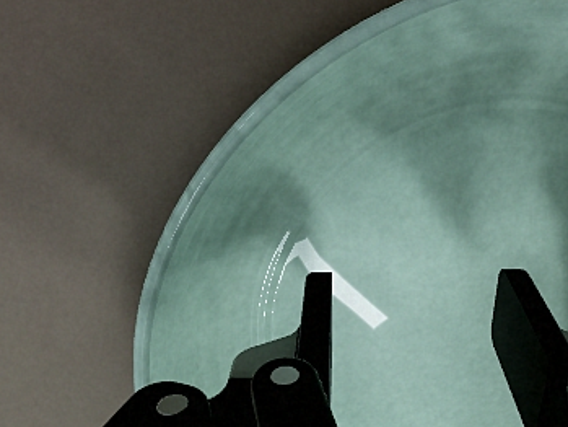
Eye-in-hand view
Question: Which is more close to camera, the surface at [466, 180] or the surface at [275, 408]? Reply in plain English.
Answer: Closer: the surface at [275, 408]

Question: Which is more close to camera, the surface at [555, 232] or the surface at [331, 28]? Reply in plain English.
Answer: Closer: the surface at [331, 28]

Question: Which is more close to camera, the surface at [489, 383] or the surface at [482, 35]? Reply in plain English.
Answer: Closer: the surface at [482, 35]

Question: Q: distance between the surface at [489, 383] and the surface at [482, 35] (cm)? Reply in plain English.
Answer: Around 11.4 cm, point to point.

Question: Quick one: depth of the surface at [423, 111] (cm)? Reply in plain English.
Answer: Looks like 14.6 cm.

